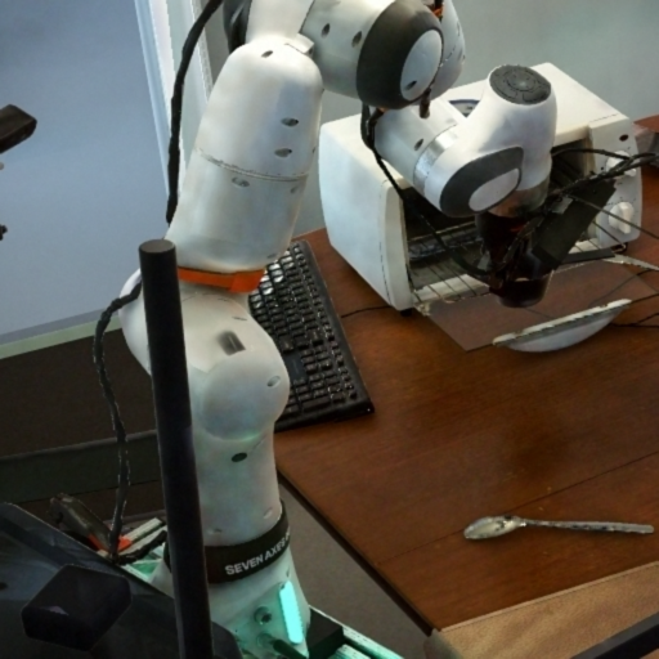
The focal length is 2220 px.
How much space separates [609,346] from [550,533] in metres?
0.404

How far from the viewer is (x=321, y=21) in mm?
2029

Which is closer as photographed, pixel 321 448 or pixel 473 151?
pixel 473 151

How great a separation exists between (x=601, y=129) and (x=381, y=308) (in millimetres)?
370

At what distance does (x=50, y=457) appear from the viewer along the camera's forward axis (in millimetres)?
3634

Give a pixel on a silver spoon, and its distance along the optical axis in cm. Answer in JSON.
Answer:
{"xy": [498, 528], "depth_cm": 244.6}

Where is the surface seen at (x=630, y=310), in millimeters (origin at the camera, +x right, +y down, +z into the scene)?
(387, -24, 2856)

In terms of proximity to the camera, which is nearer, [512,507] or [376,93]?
[376,93]

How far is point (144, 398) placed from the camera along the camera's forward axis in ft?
14.151

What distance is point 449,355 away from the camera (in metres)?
2.808

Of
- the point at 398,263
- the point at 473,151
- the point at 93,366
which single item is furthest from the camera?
the point at 93,366

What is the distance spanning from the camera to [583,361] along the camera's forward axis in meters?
2.761

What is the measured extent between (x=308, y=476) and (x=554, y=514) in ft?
0.997

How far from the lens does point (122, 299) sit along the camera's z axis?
212.9 centimetres

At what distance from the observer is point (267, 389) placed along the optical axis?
2.015 metres

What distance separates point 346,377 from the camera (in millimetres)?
2741

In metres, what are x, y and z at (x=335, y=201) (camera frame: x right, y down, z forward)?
(0.008, -0.172, 2.968)

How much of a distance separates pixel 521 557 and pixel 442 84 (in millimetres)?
544
